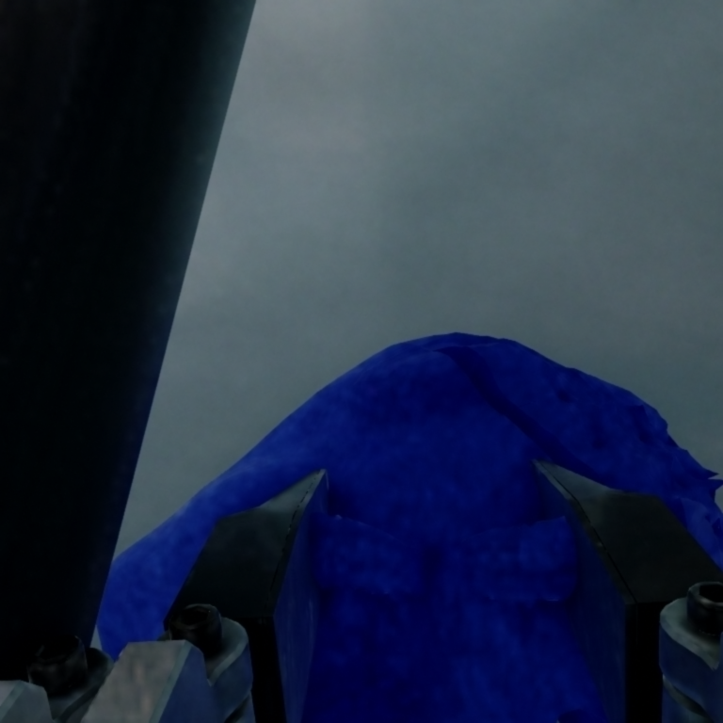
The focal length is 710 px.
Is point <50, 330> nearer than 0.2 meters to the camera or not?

Yes.

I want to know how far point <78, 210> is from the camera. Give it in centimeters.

Roughly 8.3 centimeters.

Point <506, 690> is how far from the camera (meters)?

0.117 meters.

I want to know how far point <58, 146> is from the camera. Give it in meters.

It's 0.085 meters away.

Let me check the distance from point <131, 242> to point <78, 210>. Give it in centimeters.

Straight line: 0.7 centimeters.

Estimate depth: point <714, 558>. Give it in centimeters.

11.1 centimeters or so.

